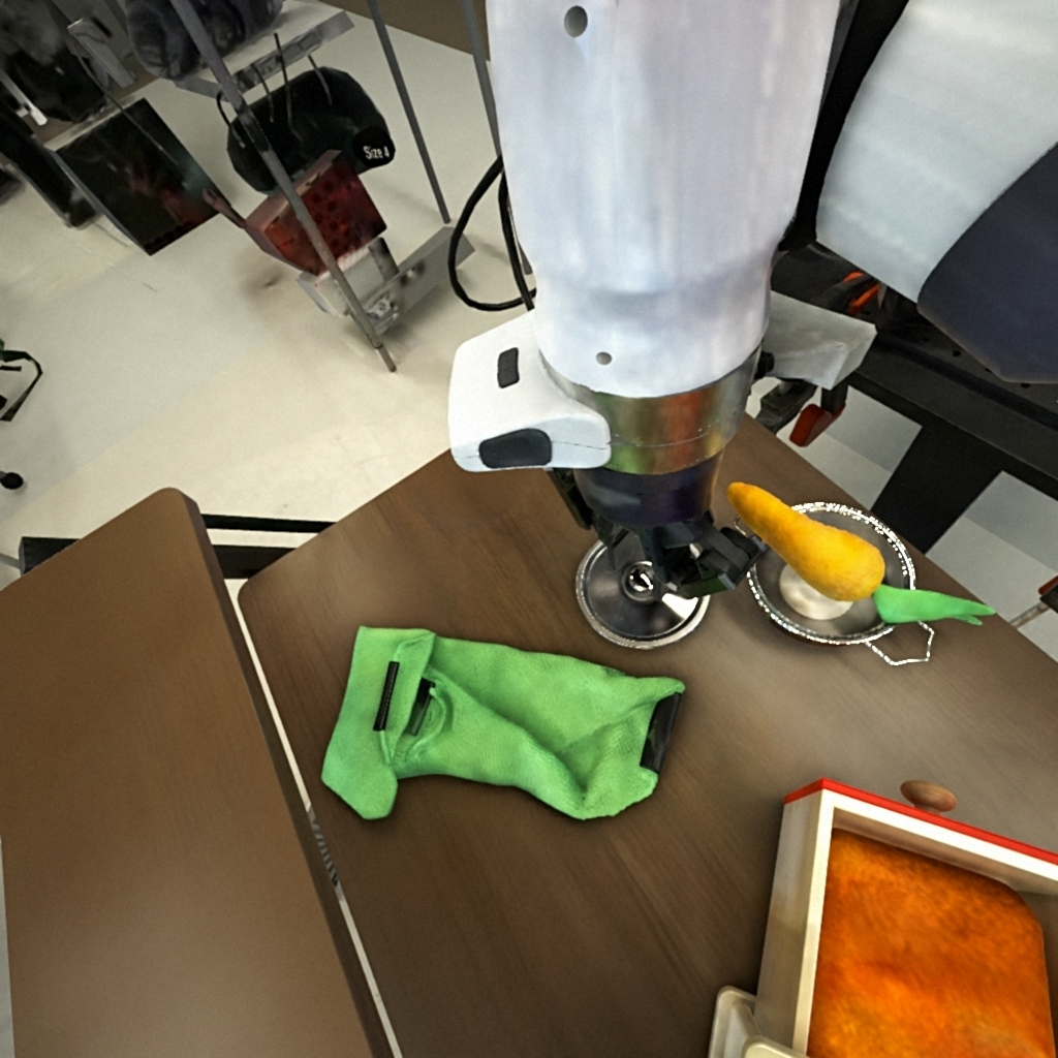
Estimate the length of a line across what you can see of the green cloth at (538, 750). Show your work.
Physical span: about 22.3 cm
Endpoints: (340, 713), (661, 773)
Span in pixels = sqrt((661 - 340)^2 + (773 - 713)^2) = 327 px
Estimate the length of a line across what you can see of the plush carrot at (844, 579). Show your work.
Physical span: about 4.1 cm
Endpoints: (834, 600), (865, 541)
Span in pixels = sqrt((865 - 834)^2 + (600 - 541)^2) = 67 px
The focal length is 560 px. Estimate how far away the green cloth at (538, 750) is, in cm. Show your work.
Depth = focal length * physical span / span in pixels = 560 * 22.3 / 327 = 38.2 cm
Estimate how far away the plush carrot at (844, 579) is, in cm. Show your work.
Depth = focal length * physical span / span in pixels = 560 * 4.1 / 67 = 34.3 cm
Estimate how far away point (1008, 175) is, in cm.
12.5
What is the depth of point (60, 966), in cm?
25.6
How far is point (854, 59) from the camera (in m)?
0.142
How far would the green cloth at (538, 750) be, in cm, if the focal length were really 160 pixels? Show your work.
Depth = focal length * physical span / span in pixels = 160 * 22.3 / 327 = 10.9 cm
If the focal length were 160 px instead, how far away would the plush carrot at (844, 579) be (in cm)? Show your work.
Depth = focal length * physical span / span in pixels = 160 * 4.1 / 67 = 9.8 cm
